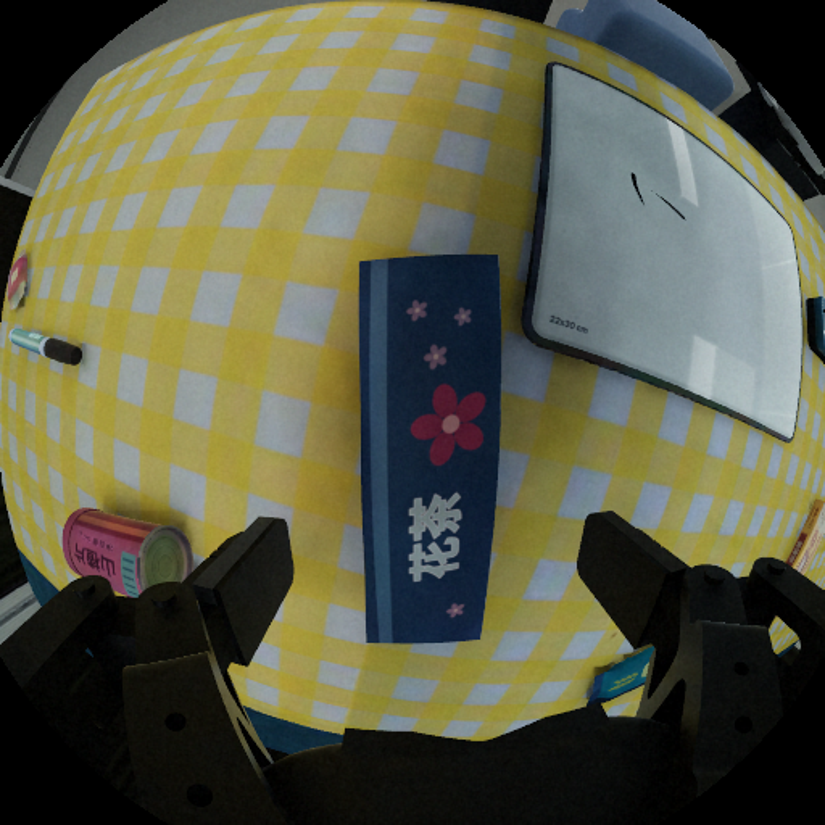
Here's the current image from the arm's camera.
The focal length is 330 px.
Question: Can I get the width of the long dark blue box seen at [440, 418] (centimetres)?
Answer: Just about 5.0 cm.

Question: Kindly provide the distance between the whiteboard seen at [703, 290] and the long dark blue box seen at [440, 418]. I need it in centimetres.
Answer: About 19.4 cm apart.

